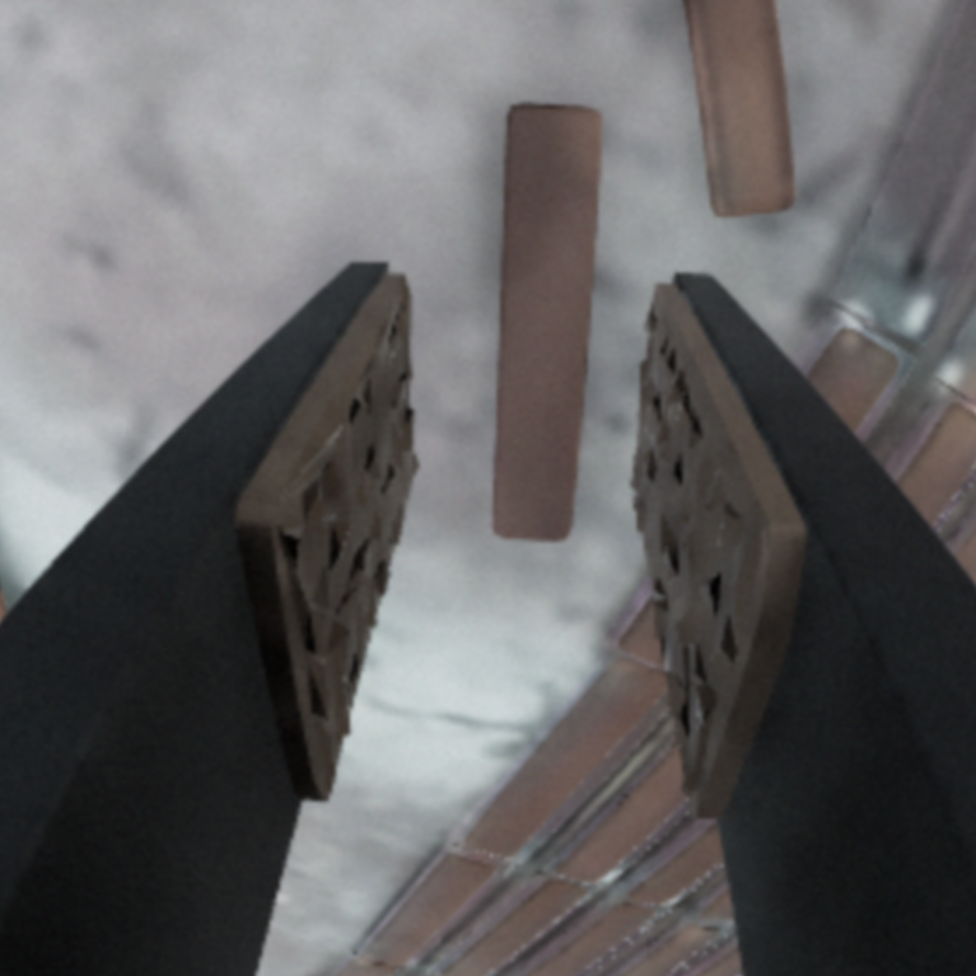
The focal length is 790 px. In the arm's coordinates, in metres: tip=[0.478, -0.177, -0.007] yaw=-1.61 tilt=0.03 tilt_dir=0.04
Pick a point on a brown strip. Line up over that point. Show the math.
Brown strip: at (529, 393)
Going straight down, the gripper lands at: (530, 317)
Offset right in the image ≈ 0.000 m
Offset up in the image ≈ -0.011 m
Image right, in the arm's axes = (cos(yaw), sin(yaw)) = (cos(-1.61), sin(-1.61)) = (-0.039, -0.999)
Image up, in the arm's axes = (-sin(yaw), cos(yaw)) = (0.999, -0.039)
Move = offset right * image right + offset up * image up = 0.000 * (-0.039, -0.999) + (-0.011) * (0.999, -0.039) = (-0.011, 0.000) m
Goal = tip + move = (0.478, -0.177) + (-0.011, 0.000) = (0.467, -0.177) m
Length of the move = sqrt((-0.011)^2 + 0.000^2) = 0.011 m
Lined up before the move (within 0.02 m)? 0.011 < 0.02, so yes
